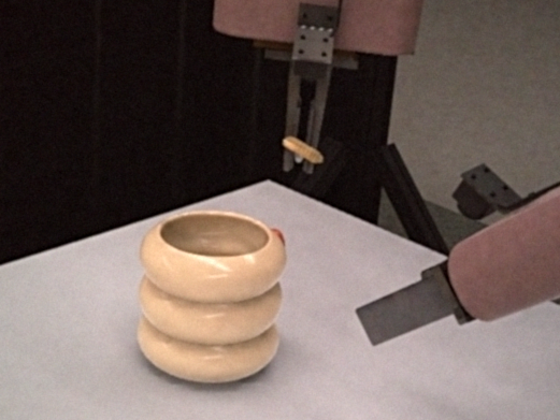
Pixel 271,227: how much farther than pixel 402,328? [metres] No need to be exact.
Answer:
0.4
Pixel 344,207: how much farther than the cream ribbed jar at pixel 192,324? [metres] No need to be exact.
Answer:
1.5
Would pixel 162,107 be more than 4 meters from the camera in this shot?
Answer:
nope
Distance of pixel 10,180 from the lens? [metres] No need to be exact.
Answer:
2.2
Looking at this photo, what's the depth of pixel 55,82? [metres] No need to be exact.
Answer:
2.3
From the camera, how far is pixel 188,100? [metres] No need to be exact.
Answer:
2.5
